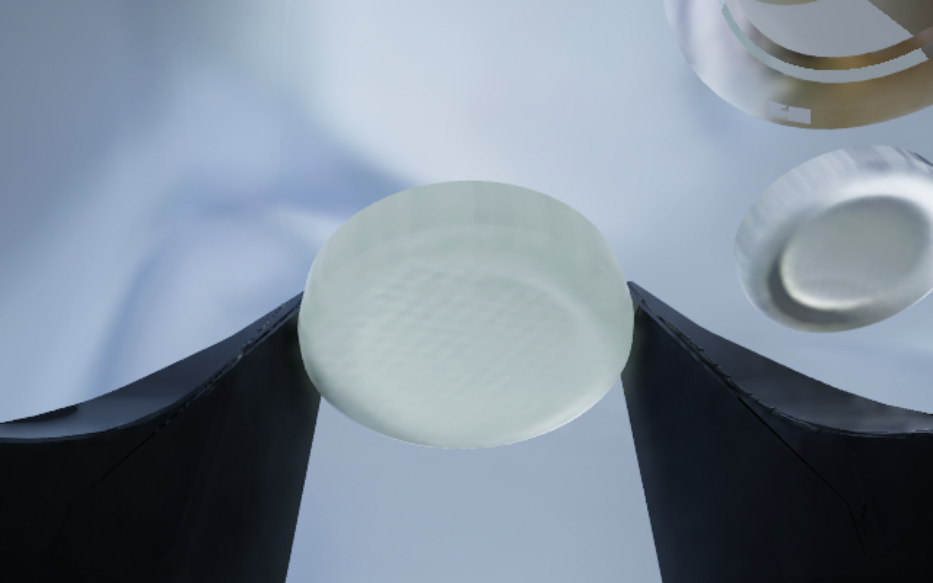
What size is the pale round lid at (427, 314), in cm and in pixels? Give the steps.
Actual span ~ 6.0 cm
Edge pixels: (299, 314), (634, 314)
Span in the image = 634 - 299 = 335 px
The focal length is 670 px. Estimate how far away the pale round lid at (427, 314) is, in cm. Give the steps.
Distance from the camera = focal length * actual span / span in the image = 670 * 6.0 / 335 = 12.0 cm
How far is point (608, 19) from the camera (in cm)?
17.7
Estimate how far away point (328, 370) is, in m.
0.129
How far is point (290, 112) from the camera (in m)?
0.197
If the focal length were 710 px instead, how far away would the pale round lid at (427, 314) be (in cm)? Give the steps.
Distance from the camera = focal length * actual span / span in the image = 710 * 6.0 / 335 = 12.7 cm
